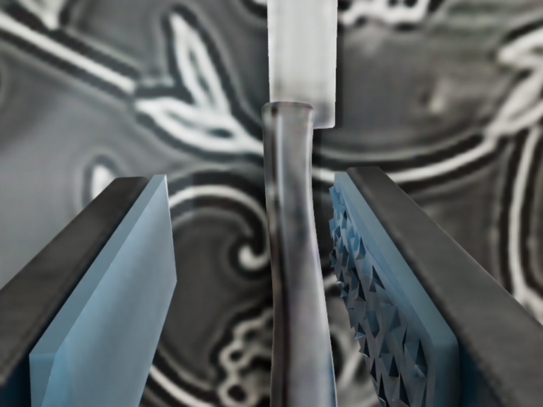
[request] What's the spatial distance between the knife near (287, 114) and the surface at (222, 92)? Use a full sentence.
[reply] The vector from the knife near (287, 114) to the surface at (222, 92) has a length of 1.8cm.
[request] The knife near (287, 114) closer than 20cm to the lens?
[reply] Yes.
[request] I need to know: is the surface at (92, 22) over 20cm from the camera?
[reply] No.
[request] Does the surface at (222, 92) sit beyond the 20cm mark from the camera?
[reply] No.
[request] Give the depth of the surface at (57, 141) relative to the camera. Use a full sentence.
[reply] From the viewpoint of this photo, the surface at (57, 141) is 11.6cm away.
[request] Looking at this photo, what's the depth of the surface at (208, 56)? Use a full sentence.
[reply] Along the camera's viewing axis, the surface at (208, 56) is 11.5cm out.
